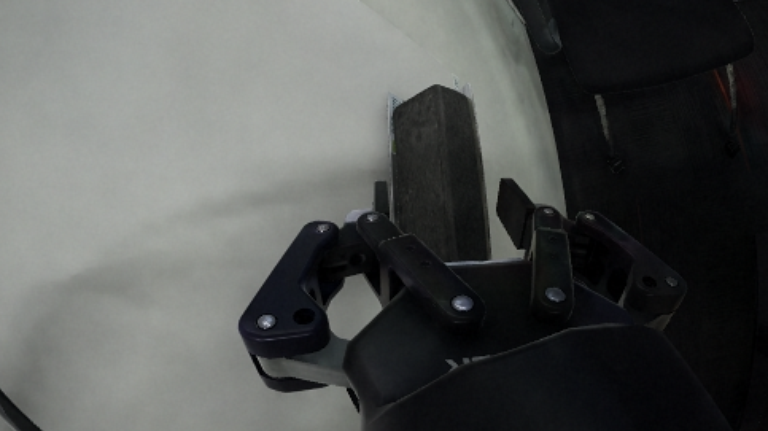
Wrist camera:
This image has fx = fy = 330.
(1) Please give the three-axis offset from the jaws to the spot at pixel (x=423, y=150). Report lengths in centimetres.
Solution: 0.7 cm left, then 1.2 cm up, then 3.7 cm forward.
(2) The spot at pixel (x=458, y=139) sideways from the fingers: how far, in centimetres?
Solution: 1.4 cm right.
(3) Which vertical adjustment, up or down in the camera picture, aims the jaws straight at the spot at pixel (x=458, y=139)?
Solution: Up.
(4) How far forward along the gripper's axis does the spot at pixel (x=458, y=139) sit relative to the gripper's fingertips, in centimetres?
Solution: 3.3 cm.
